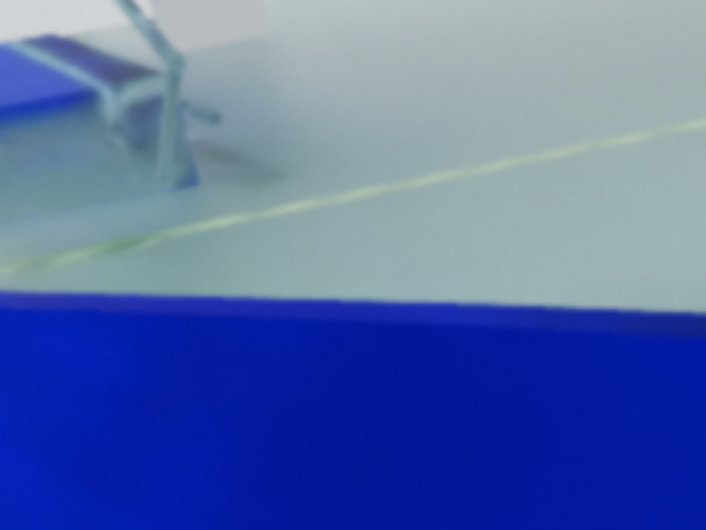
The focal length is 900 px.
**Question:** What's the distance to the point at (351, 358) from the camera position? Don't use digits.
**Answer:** one hundred sixty-four millimetres

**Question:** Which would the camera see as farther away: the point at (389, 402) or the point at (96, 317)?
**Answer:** the point at (96, 317)

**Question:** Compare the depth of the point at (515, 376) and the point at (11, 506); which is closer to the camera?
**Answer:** the point at (515, 376)

